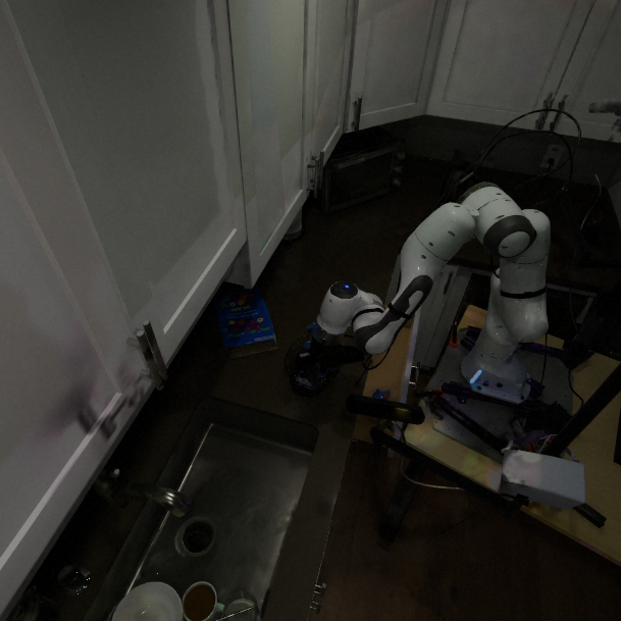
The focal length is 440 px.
- Pick the nearer of the corner cabinet door @ 400,21 and the cup @ 204,608.
- The cup, I think.
- Which is more close to camera, the blue cardboard snack box @ 249,329 or the spot at pixel 42,396?
- That would be the spot at pixel 42,396.
- Tell me which of the spot at pixel 60,124 and the spot at pixel 307,412 is more distant from the lens.
- That's the spot at pixel 307,412.
- ok so the spot at pixel 71,451 and the spot at pixel 246,578, which one is further away from the camera in this shot
- The spot at pixel 246,578, by depth.
- Based on this photo, what's the distance between the cup @ 204,608 and the corner cabinet door @ 400,21?
- Roughly 1888 mm.
- Which is nearer to us in this shot, the spot at pixel 620,109 or the spot at pixel 115,73?
- That's the spot at pixel 115,73.
